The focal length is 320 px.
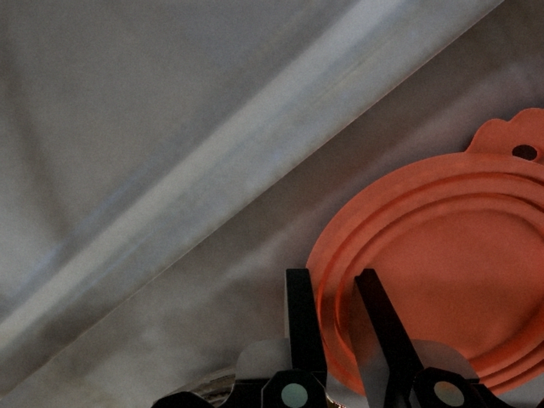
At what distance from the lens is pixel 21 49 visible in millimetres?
88

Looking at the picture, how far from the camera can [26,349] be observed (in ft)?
0.22

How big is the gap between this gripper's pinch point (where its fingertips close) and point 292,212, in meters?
0.03

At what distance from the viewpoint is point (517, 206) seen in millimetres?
86

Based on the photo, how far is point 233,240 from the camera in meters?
0.11

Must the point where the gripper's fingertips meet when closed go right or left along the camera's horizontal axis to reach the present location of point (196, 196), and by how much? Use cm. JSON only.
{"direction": "left", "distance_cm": 3.0}

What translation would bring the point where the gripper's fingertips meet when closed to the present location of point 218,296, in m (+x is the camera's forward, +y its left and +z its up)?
(0.017, 0.037, -0.005)

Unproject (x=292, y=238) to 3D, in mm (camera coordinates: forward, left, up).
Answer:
(110, -7, -12)

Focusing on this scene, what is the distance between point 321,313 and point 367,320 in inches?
0.83

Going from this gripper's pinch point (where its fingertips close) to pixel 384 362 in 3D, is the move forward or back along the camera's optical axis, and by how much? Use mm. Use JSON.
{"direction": "back", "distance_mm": 34}

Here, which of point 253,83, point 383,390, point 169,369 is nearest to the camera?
point 383,390

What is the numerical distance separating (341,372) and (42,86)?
0.422ft

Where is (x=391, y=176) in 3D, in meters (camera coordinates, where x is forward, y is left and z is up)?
(0.088, -0.033, 0.008)

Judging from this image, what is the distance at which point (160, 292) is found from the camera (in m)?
0.12

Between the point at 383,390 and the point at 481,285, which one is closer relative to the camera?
the point at 383,390

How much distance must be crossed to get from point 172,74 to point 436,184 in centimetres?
7.8

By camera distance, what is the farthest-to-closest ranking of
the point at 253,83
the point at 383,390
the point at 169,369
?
the point at 169,369
the point at 253,83
the point at 383,390

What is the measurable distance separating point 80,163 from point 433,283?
0.386 ft

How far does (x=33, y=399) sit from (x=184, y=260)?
80 mm

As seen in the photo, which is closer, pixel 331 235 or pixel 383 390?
pixel 383 390

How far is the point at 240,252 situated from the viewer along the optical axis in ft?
0.37

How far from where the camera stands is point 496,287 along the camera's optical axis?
0.10 m

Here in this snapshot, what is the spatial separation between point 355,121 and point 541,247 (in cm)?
6.8

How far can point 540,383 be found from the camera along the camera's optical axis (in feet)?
0.45

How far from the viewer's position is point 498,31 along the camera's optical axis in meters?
0.08

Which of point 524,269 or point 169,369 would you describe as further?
point 169,369

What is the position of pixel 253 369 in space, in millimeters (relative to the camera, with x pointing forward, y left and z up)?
(68, 4, -35)
